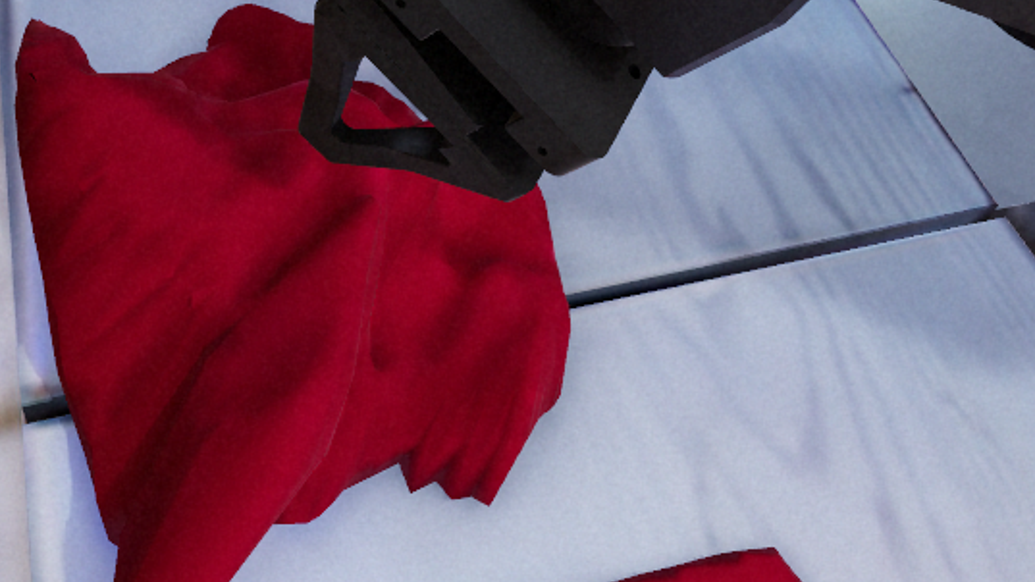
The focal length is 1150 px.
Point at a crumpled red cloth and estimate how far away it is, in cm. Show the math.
Position in the image: (399, 345)
Endpoints: (56, 360), (560, 279)
Size in the image = √((560 - 56)² + (360 - 279)²) = 510 px
Physical size ≈ 16.7 cm
Depth = focal length × physical size / size in the image = 1150 × 16.7 / 510 = 37.7 cm
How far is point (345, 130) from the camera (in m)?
0.317
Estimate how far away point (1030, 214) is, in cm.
125.5
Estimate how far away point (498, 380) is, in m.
0.379
